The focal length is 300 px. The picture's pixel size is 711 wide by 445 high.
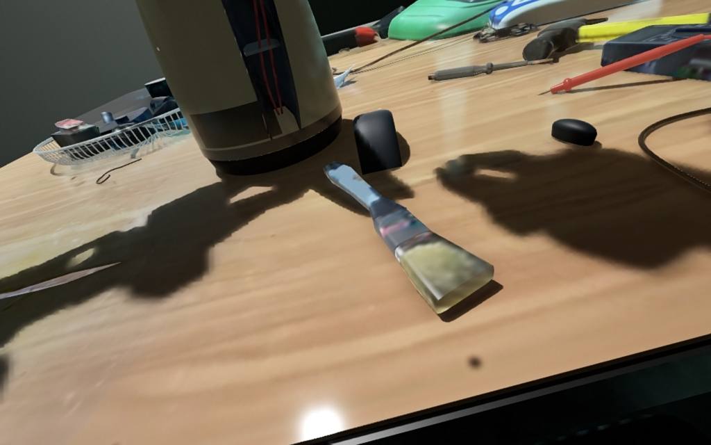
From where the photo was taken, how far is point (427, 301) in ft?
0.41

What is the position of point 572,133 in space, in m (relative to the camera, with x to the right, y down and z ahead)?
(0.141, -0.058, 0.197)

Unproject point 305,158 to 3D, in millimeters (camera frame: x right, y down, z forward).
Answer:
(-46, -60, 282)

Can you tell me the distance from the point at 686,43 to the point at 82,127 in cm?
70.5

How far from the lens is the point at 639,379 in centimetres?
10.0

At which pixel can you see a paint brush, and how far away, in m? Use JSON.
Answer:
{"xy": [412, 249], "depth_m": 0.141}

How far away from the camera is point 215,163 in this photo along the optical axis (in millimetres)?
284

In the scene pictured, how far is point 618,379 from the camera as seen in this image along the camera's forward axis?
0.10 metres

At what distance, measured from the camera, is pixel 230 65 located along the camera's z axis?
22.3 cm

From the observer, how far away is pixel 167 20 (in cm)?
21.3

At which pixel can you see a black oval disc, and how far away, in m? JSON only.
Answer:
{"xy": [562, 128], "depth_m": 0.202}

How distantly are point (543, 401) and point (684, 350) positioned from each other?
0.05 m

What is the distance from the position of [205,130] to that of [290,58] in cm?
9.3

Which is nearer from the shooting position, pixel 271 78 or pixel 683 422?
pixel 271 78

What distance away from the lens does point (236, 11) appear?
18.1cm

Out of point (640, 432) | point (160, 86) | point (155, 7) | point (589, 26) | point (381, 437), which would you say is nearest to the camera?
point (381, 437)

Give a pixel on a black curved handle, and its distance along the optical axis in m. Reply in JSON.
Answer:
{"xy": [373, 136], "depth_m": 0.231}

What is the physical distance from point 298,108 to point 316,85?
0.04m

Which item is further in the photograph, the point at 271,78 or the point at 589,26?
the point at 589,26

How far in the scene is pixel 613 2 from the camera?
0.51m
